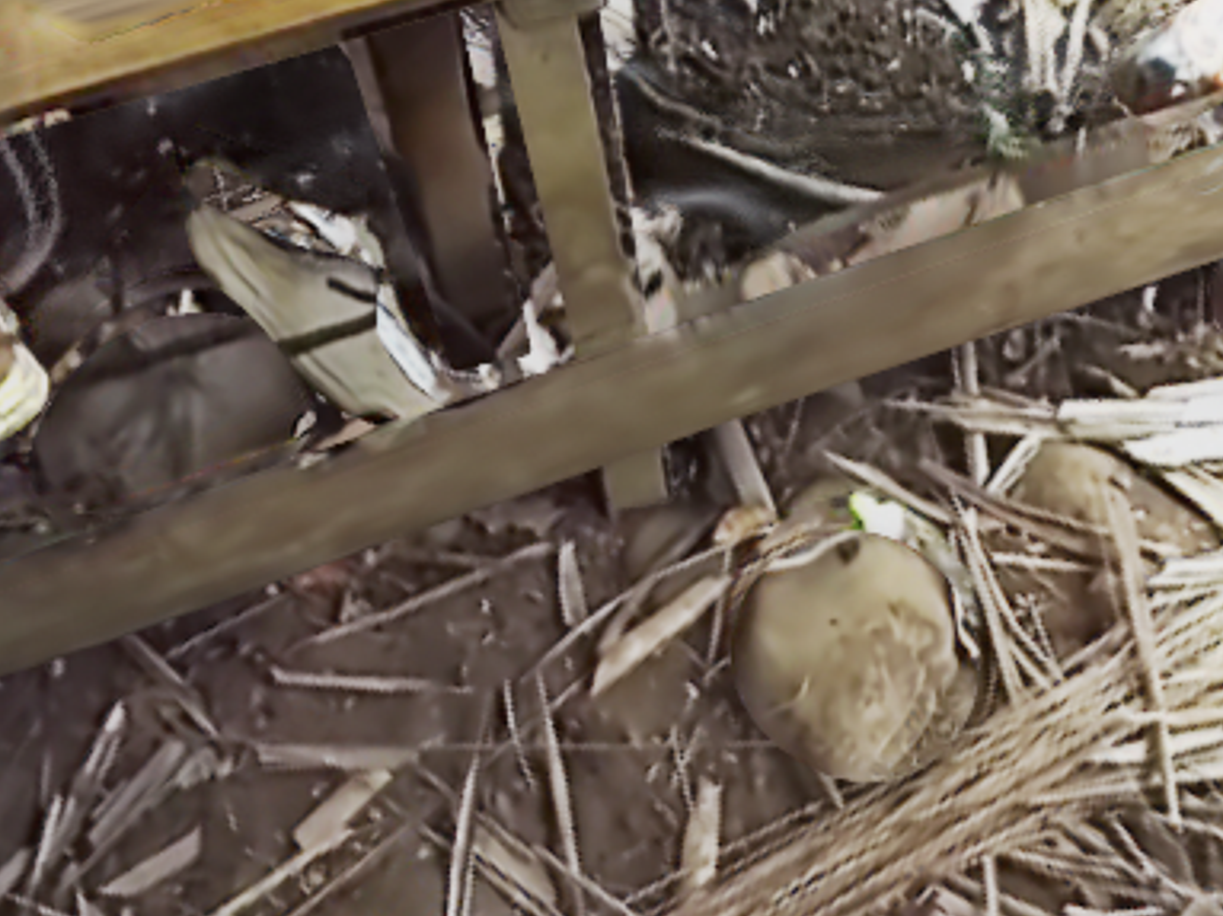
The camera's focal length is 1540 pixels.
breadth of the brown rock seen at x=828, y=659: 17.5 cm
